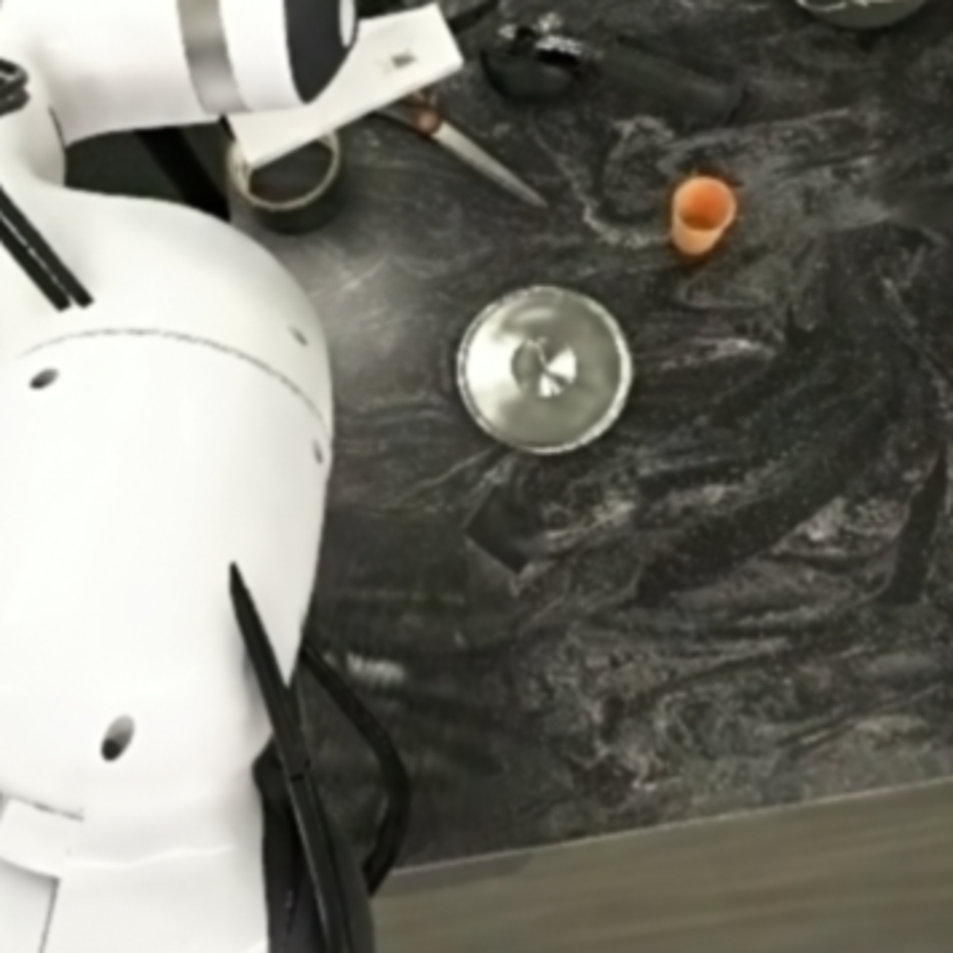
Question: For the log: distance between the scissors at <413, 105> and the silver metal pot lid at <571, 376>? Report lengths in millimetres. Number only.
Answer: 247

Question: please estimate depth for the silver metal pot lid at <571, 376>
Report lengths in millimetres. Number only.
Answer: 813

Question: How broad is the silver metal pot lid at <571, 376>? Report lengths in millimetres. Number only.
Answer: 122

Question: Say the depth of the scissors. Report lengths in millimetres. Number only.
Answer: 891

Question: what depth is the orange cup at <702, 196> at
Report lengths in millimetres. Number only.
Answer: 816

